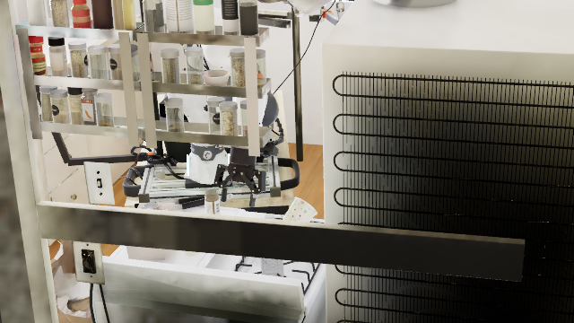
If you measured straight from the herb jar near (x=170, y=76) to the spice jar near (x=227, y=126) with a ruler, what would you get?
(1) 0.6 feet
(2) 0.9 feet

1

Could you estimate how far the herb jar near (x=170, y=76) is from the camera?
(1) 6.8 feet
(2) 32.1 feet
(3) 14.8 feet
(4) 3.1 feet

1

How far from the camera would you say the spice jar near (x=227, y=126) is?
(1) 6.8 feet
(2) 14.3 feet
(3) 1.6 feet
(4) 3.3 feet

1

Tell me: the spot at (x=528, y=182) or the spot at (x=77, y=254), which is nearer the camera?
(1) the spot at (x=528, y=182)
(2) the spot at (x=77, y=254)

1

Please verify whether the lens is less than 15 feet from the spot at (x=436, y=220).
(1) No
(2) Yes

2

